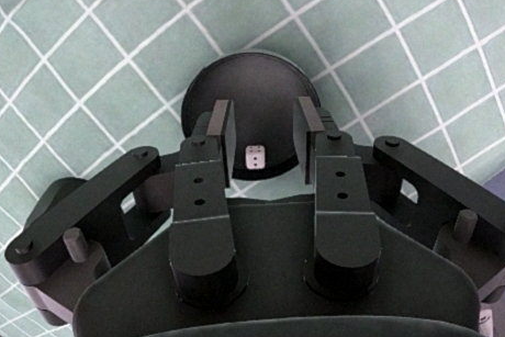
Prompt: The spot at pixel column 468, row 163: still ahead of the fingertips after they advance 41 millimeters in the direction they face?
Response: Yes.

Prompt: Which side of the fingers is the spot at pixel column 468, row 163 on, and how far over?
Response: For the spot at pixel column 468, row 163: 0.153 meters right.

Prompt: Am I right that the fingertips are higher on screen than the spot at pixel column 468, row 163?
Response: Yes.

